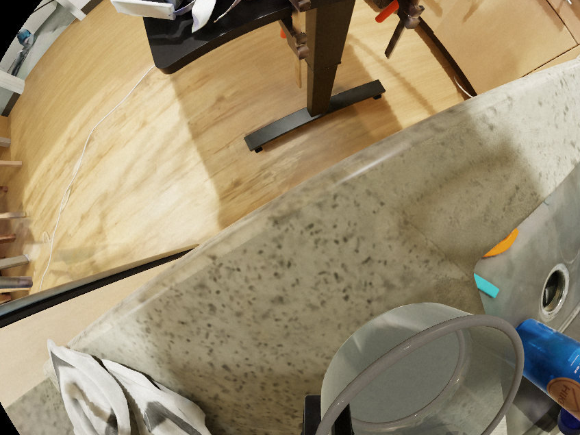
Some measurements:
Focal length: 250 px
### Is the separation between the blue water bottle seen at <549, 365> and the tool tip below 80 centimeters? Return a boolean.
true

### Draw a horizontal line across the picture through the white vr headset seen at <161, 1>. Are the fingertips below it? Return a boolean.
true

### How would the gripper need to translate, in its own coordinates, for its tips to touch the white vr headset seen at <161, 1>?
left: 20.3 centimeters, up: 34.5 centimeters and forward: 16.2 centimeters

